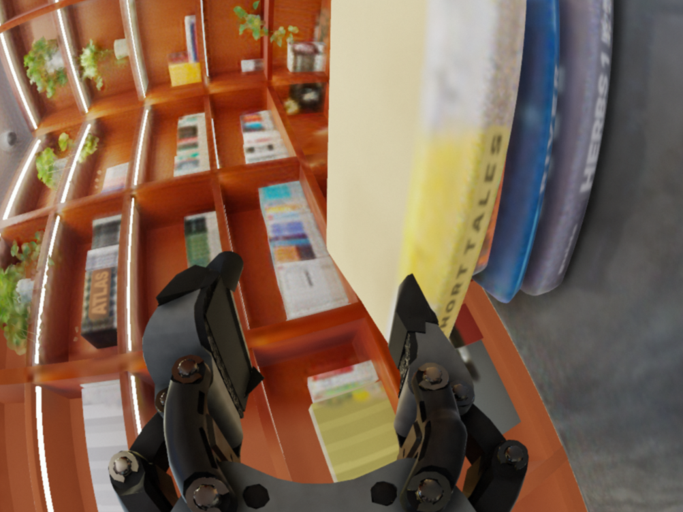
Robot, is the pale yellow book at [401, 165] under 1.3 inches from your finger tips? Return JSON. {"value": false}
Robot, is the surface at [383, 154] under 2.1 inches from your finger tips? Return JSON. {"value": false}
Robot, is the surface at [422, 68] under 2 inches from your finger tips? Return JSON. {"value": false}
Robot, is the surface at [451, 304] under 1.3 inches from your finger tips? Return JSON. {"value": false}
